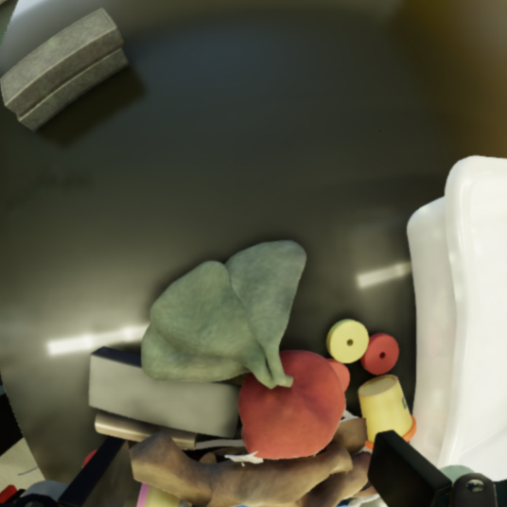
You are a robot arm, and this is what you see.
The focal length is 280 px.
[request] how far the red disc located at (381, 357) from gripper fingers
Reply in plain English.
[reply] Straight-line range from the fingertips to the red disc located at (381, 357): 181 mm.
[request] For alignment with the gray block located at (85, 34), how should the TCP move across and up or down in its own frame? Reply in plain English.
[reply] To center the gray block located at (85, 34) on the tool axis, the gripper moves 140 mm to the left and 286 mm up.
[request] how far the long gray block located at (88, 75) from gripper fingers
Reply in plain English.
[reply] Straight-line range from the fingertips to the long gray block located at (88, 75): 320 mm.
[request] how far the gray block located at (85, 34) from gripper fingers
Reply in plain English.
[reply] Straight-line range from the fingertips to the gray block located at (85, 34): 325 mm.
